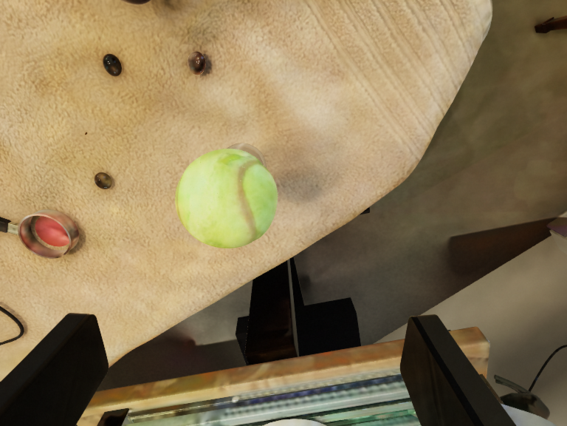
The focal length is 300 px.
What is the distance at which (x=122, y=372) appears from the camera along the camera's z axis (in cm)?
147.0

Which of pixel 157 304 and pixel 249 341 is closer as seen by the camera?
pixel 157 304

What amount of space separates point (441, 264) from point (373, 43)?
123.6 centimetres

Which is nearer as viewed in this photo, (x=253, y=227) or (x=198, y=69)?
(x=253, y=227)

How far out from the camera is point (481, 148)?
1074mm

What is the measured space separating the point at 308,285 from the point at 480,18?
115.4 cm

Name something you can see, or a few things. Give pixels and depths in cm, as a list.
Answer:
- bead (195, 63): 23.0 cm
- tennis ball (228, 199): 16.6 cm
- chair (551, 25): 87.7 cm

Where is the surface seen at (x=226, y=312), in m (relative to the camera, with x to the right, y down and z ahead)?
(-0.252, 0.437, 1.340)

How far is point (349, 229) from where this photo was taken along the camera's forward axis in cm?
119.1

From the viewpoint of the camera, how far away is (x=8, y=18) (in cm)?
22.5

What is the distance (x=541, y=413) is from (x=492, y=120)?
941mm

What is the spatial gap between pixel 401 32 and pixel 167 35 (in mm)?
177

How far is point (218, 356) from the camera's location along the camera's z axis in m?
1.446

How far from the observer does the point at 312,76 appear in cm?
24.5

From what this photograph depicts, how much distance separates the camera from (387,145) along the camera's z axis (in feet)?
0.881

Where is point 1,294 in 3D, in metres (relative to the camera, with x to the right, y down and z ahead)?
(-0.298, 0.086, 0.322)

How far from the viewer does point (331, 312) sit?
108.3 cm

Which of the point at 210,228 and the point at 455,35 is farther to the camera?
the point at 455,35
